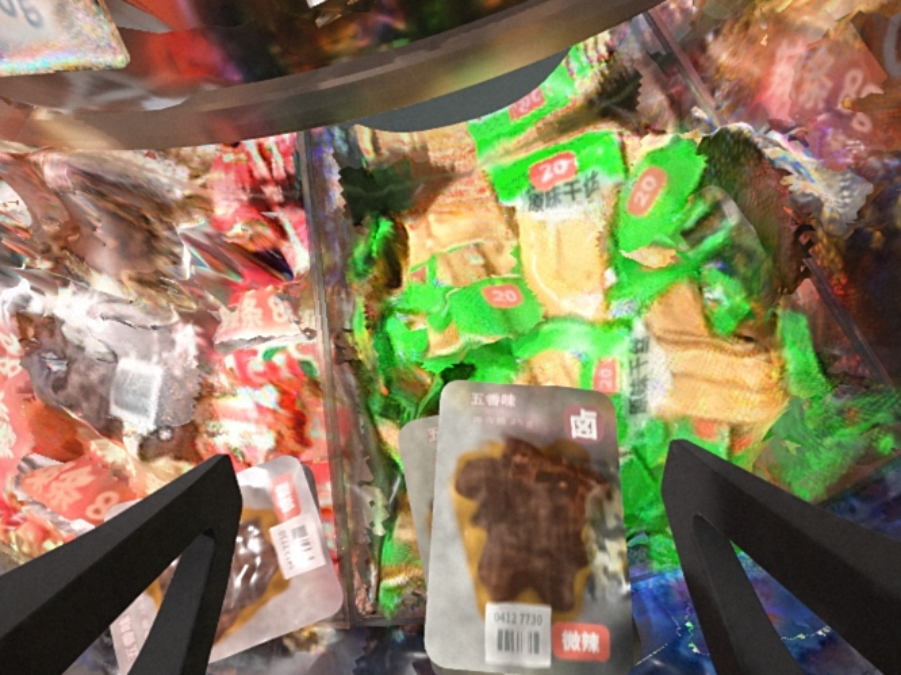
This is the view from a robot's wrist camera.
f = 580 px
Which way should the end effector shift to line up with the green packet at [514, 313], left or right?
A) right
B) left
A

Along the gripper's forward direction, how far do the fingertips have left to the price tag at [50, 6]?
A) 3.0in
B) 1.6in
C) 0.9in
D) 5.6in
A

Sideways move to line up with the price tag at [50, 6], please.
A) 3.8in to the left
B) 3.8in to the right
A

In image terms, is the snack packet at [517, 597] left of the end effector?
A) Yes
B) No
B

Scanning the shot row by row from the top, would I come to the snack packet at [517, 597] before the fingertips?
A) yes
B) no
B

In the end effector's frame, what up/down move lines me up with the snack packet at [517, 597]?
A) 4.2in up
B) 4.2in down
B

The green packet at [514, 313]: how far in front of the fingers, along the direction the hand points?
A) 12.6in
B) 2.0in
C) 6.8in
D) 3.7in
C

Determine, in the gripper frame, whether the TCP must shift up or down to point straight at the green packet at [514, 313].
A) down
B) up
A

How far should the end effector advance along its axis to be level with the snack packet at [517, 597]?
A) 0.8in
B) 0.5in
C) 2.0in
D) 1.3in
C

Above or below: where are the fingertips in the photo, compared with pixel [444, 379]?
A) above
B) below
B

